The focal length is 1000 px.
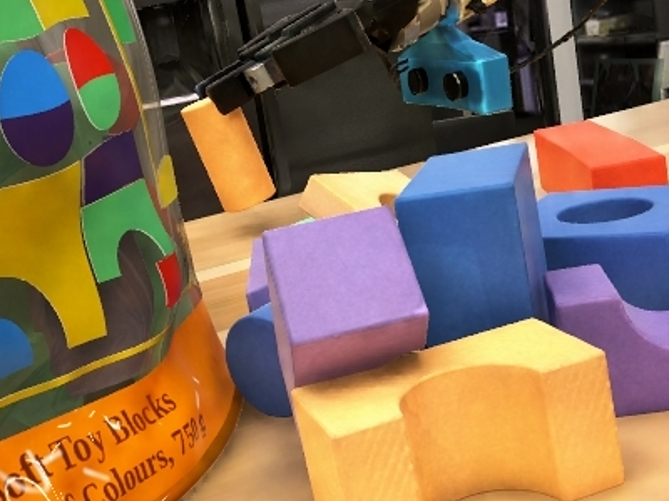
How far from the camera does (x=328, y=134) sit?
2.64 metres

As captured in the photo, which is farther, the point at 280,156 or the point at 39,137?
the point at 280,156

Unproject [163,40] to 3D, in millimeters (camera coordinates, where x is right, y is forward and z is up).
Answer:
(-433, 2496, 531)

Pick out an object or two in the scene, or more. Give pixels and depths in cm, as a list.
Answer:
- orange cylinder [216, 142]: 65.0 cm
- purple block [367, 271]: 26.6 cm
- light orange arch block [442, 433]: 26.8 cm

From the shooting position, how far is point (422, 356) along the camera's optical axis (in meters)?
0.28

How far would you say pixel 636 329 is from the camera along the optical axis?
29.7 centimetres

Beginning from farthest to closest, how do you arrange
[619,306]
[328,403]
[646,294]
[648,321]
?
1. [646,294]
2. [648,321]
3. [619,306]
4. [328,403]

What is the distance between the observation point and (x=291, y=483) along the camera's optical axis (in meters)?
0.30

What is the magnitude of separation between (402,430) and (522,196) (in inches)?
4.06

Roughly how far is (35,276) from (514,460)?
0.464 ft

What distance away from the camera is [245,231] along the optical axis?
690mm

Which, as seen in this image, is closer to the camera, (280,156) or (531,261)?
(531,261)

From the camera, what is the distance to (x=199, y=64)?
2553 millimetres

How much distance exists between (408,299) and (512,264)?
5.1 cm

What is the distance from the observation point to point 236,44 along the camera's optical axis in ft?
8.06

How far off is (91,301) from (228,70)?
40.5 cm

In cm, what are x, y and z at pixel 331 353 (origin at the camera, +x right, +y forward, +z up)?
(-0.1, 26.3, -2.7)

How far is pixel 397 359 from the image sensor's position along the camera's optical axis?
0.28 m
